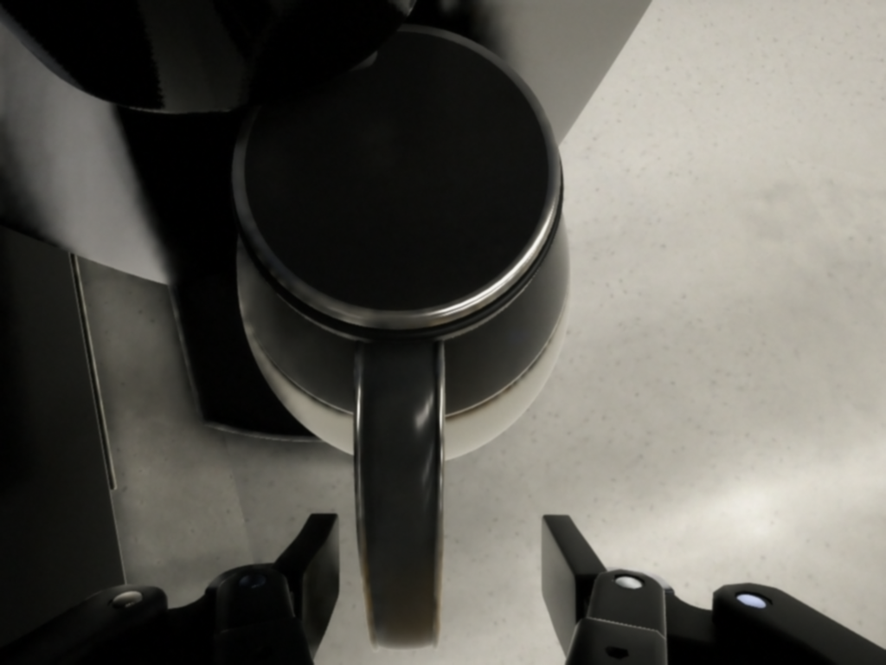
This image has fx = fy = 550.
- vertical aim offset for the surface at [468, 621], gripper frame (cm; positive means down): 10.3
- fingers closest to the surface at [517, 313] or the surface at [737, 107]: surface at [517, 313]
- fingertip approach distance the surface at [468, 621] (cm): 15.6
- the surface at [468, 621] offset left or right of the gripper (cm; count right as positive): 1.4
